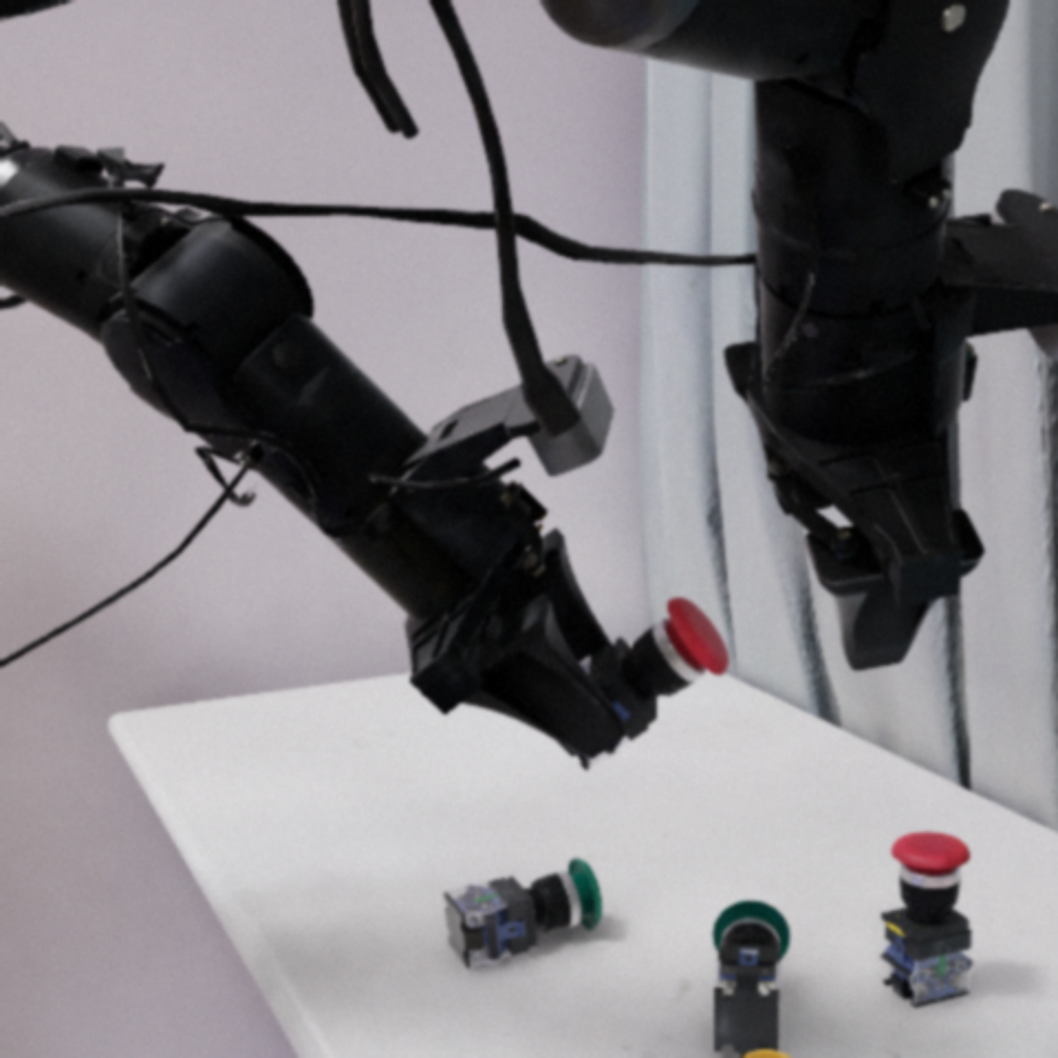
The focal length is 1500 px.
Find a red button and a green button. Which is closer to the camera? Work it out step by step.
Red button: pixel (671, 664), depth ≈ 61.8 cm
Green button: pixel (757, 973), depth ≈ 68.7 cm
Comparison: 61.8 < 68.7
Answer: red button
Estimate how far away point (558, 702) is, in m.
0.611
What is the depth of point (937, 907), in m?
0.724
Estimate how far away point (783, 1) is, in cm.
34.7
